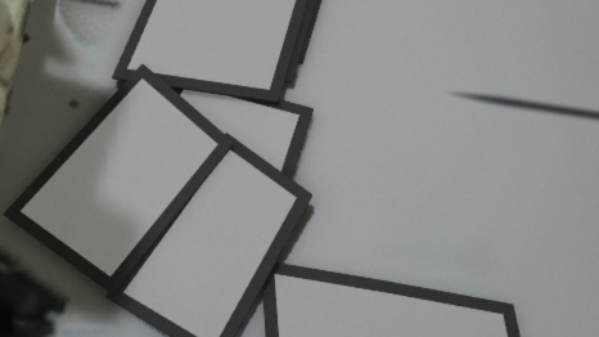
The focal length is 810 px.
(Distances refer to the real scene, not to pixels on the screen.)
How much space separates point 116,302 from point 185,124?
0.116m

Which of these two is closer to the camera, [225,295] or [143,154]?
[225,295]

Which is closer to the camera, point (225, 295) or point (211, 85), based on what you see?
point (225, 295)

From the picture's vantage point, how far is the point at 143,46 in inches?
20.62

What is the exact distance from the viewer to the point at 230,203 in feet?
1.581

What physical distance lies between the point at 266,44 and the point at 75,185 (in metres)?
0.153

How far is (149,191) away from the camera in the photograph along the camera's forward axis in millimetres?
482

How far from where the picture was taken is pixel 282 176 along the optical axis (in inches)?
19.24

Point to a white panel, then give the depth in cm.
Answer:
[223,283], 46.4 cm

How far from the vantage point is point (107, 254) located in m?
0.467

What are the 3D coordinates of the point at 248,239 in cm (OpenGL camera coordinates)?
(-3.0, -4.2, -47.4)

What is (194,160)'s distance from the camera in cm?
48.9

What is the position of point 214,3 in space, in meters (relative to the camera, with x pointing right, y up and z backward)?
(-0.057, 0.111, -0.541)

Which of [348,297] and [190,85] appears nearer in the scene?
[348,297]

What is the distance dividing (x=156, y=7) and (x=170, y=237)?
0.162 metres

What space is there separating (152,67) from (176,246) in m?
0.122

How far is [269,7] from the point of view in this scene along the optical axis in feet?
1.778

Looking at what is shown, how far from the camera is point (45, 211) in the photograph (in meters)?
0.477
